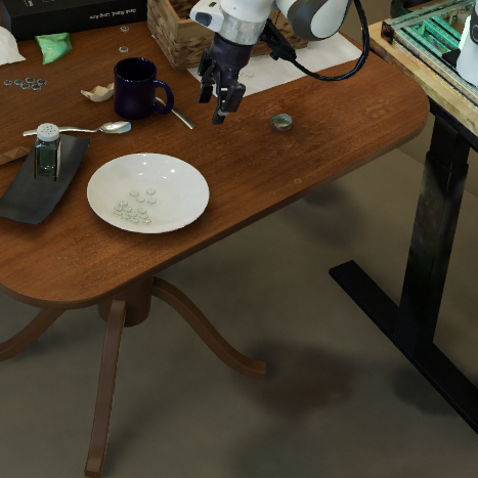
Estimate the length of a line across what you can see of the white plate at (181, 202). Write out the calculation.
True span ≈ 21.8 cm
Opposite edges: (87, 193), (208, 193)
Span in the image = 208 − 87 = 121 px
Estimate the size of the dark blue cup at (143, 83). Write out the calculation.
True span ≈ 11.8 cm
Opposite edges: (143, 58), (143, 119)
Span in the image = 119 − 58 = 61 px
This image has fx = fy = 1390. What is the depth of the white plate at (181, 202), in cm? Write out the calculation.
Depth = focal length × true span / span in the image = 1390 × 21.8 / 121 = 250.4 cm
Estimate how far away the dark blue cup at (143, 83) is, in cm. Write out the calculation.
Depth = focal length × true span / span in the image = 1390 × 11.8 / 61 = 268.9 cm
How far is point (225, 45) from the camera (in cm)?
246.4
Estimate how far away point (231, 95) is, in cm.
248.4
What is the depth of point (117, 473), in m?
3.047
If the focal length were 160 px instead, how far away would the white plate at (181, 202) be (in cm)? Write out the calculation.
Depth = focal length × true span / span in the image = 160 × 21.8 / 121 = 28.8 cm
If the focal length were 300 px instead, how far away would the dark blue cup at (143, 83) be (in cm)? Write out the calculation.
Depth = focal length × true span / span in the image = 300 × 11.8 / 61 = 58.0 cm
